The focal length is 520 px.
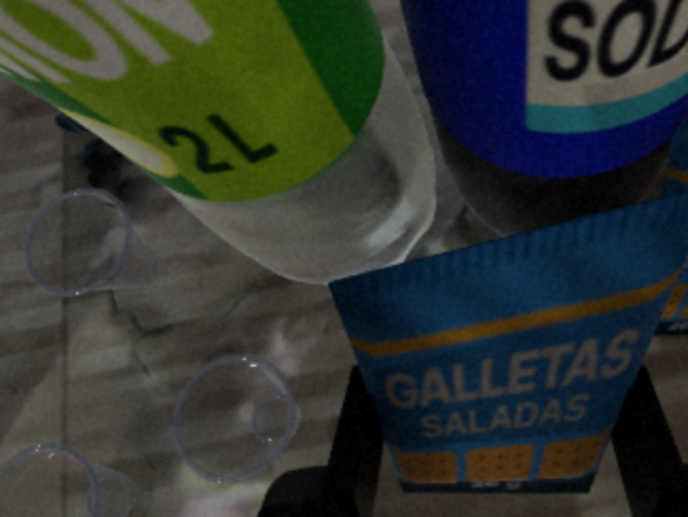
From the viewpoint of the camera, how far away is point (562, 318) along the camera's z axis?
3.69 inches

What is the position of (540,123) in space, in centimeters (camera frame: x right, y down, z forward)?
(5.3, -3.6, 13.6)

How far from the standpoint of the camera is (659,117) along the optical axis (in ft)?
0.437

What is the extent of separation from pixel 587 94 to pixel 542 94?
0.42 inches

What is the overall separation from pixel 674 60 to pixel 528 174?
58 mm

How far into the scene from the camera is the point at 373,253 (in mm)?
213

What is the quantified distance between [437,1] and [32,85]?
0.278ft

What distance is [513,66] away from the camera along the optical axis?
0.121 m

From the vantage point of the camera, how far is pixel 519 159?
0.157 metres

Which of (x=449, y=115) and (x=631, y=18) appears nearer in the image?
(x=631, y=18)

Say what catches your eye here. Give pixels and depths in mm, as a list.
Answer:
- clear plastic cup [238,435]: 255 mm
- blue cracker packet [542,399]: 110 mm

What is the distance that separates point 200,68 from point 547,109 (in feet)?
0.261

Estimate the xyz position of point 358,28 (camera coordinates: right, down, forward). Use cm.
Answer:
(0.6, -6.0, 14.8)

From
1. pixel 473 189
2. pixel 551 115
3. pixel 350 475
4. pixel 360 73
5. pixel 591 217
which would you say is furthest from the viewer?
pixel 473 189

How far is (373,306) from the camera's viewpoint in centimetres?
10.2

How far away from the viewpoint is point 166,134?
0.138m

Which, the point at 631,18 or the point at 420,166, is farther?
the point at 420,166

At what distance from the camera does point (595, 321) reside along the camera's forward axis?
3.65 inches
